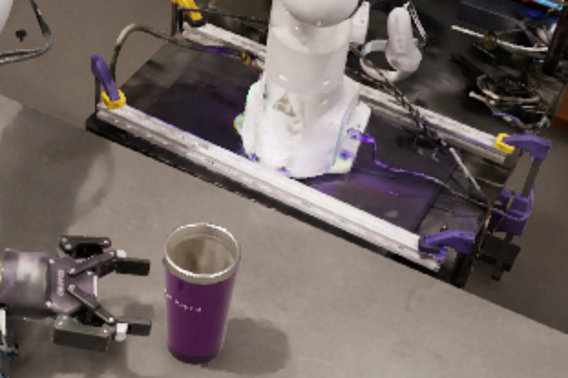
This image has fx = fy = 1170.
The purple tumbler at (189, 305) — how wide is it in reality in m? 0.08 m
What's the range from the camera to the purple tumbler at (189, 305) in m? 1.27 m
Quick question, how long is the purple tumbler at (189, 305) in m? 0.17 m
